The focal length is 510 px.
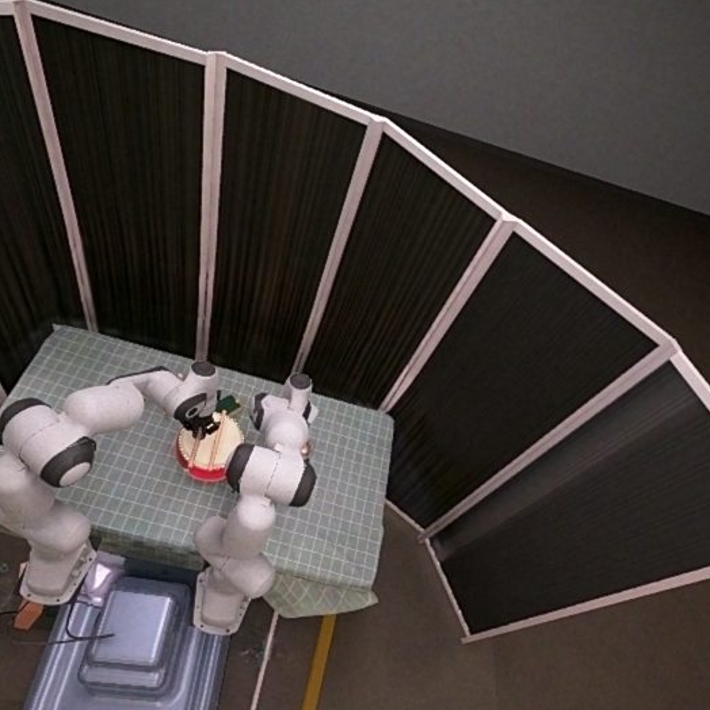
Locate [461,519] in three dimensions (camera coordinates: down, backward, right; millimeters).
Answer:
(744, -2234, 479)

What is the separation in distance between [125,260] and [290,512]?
1.219m

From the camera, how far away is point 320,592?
172.4 centimetres

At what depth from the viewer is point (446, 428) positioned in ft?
6.636

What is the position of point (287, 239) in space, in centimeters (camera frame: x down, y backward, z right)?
(-42.6, -190.2, -24.9)

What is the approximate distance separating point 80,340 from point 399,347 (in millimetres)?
1234

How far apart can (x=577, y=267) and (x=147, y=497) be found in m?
1.518

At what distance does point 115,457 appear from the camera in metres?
1.743

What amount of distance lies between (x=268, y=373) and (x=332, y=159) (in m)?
1.235

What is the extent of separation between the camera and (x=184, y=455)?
5.507 feet

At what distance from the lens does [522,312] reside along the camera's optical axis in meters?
1.535

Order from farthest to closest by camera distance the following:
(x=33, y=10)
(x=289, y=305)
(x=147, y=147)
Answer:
(x=289, y=305), (x=147, y=147), (x=33, y=10)

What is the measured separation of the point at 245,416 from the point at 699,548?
151.4 cm

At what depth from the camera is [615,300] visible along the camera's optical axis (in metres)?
1.320

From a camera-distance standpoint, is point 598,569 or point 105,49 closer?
point 105,49

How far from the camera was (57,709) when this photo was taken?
1.570 metres

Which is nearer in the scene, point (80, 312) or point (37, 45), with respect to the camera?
point (37, 45)

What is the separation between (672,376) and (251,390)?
4.752 ft

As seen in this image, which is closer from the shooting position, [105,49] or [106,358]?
[105,49]

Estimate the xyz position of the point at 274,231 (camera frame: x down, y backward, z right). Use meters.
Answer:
(-0.451, -1.882, -0.295)

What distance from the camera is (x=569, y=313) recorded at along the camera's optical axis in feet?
4.701

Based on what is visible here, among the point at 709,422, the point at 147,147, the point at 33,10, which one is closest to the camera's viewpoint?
the point at 709,422

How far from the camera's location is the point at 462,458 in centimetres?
205.1
